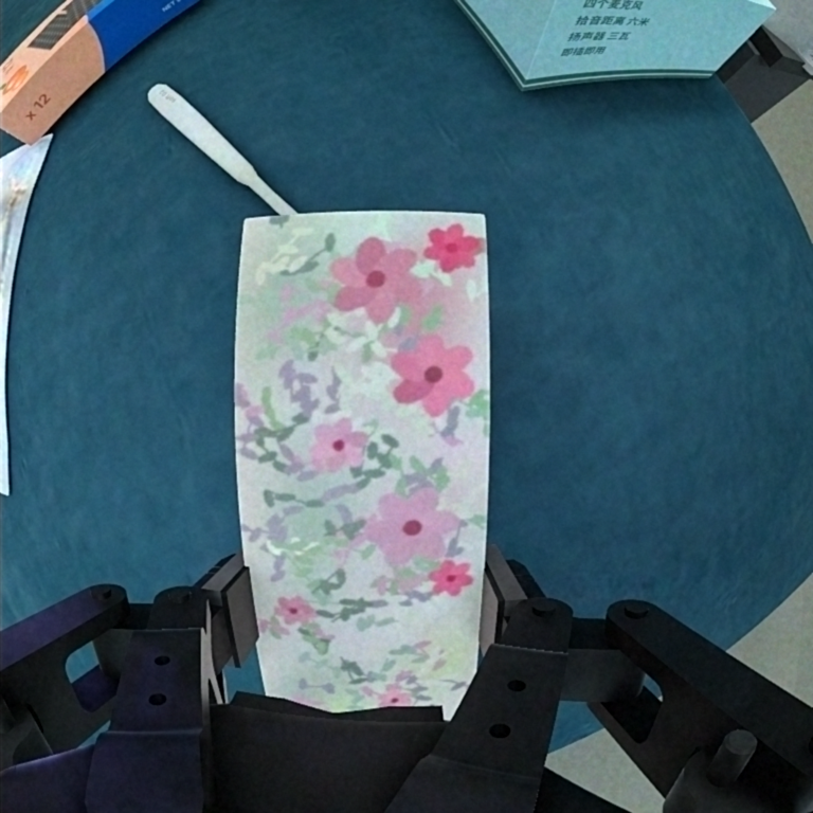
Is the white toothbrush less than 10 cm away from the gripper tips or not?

no

